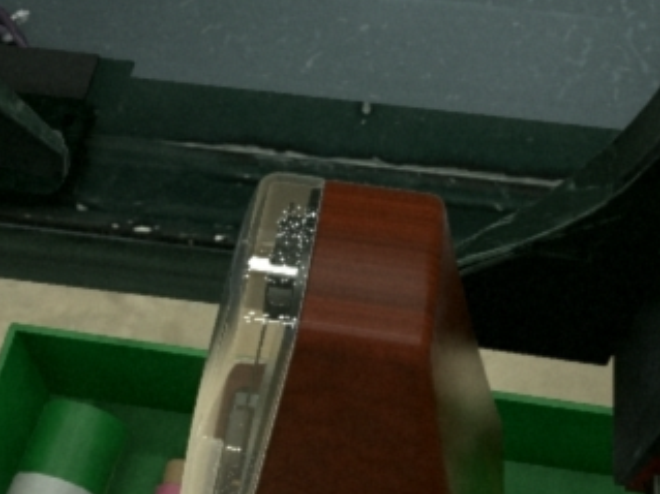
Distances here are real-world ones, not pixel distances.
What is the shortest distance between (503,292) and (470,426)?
3.6cm

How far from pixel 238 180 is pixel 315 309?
39.0 centimetres

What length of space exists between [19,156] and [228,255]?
33.4 centimetres

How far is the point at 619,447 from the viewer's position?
0.863 ft

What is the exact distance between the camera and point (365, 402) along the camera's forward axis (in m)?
0.191

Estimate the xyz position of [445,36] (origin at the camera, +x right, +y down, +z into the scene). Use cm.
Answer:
(7.3, -13.3, 62.6)

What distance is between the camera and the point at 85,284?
54.5 centimetres

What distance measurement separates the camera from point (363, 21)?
63.2 cm

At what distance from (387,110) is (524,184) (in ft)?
0.306

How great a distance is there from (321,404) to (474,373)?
0.079 m

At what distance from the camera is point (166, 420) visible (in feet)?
1.590

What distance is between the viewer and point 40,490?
0.423m

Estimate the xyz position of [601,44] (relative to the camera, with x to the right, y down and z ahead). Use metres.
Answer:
(0.170, -0.127, 0.623)

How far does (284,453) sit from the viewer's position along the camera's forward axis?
0.209 metres

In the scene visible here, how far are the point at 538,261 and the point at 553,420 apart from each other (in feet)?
0.677

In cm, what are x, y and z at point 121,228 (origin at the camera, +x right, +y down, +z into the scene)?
(-11.6, -1.0, 54.7)

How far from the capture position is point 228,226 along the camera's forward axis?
1.798 feet

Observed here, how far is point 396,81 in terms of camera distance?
1.982 feet
